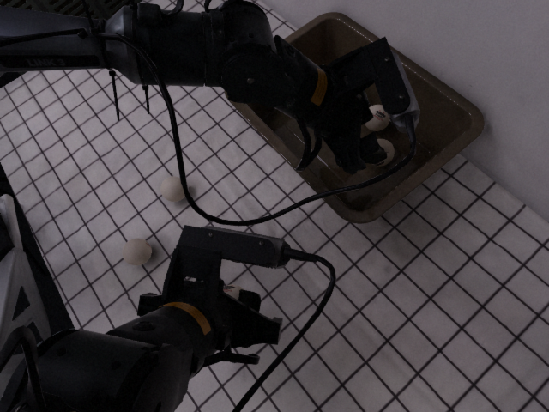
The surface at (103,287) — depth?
~49.0 centimeters
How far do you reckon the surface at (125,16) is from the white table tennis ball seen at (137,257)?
~32.0 centimeters
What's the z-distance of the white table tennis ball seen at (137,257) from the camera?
~46.4 centimeters
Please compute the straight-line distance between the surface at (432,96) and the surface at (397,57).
~16.4 centimeters
